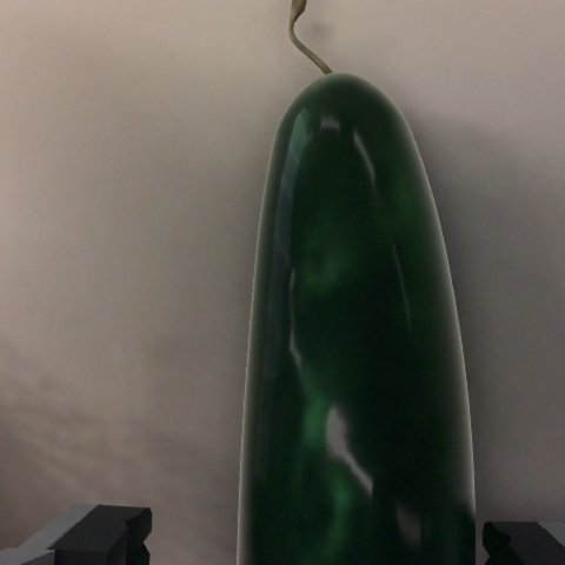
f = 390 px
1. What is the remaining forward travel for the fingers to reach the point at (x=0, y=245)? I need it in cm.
4.6 centimeters
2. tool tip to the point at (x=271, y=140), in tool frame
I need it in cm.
1.3 centimeters to the left; 9.5 centimeters up; 2.2 centimeters forward
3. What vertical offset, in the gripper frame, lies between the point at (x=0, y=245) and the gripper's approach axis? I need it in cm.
7.0 centimeters up
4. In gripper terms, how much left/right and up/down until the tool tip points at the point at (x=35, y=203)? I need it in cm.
9.2 centimeters to the left; 8.3 centimeters up
